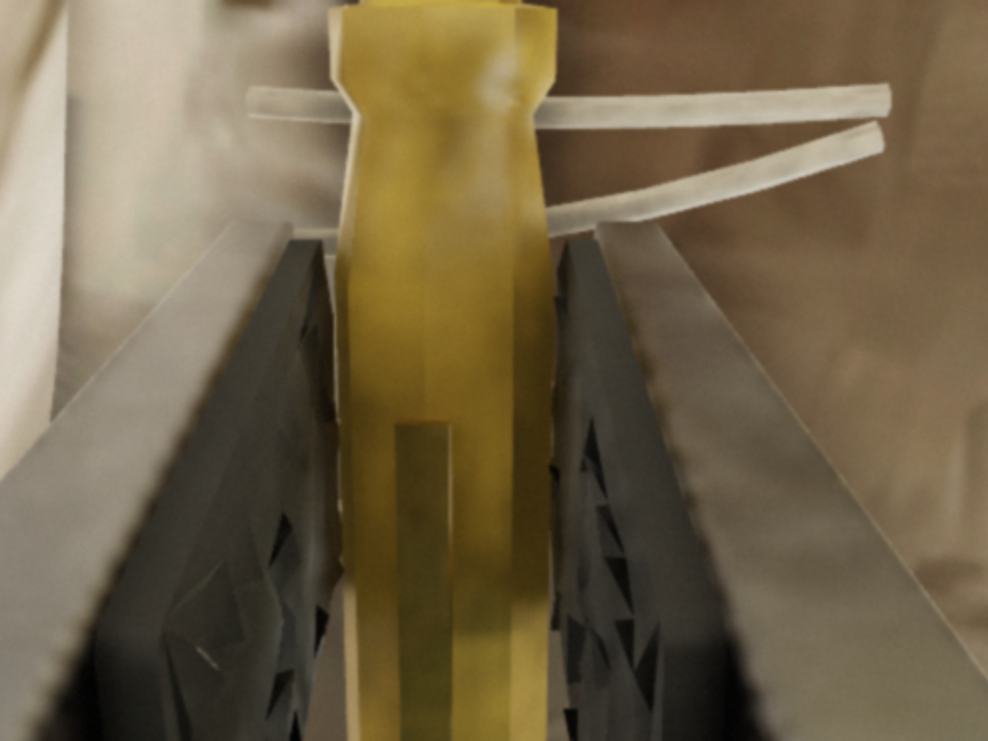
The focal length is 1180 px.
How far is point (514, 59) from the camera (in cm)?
6.5
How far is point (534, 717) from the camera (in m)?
0.081
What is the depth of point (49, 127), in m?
0.079
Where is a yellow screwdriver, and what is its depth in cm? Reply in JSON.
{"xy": [469, 268], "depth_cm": 6.8}
